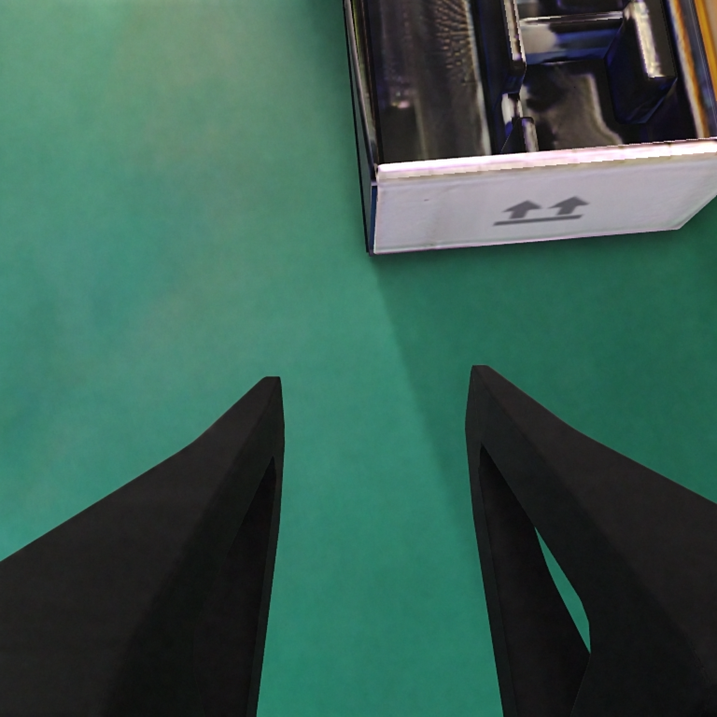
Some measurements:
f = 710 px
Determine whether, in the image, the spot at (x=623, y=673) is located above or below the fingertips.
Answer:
Below
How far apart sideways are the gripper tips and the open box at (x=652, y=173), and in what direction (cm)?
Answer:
Right 8.4 cm
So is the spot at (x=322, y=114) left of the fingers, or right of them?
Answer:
Left
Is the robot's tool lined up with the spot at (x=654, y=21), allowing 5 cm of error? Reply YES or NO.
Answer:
NO
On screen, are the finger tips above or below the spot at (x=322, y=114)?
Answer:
Below
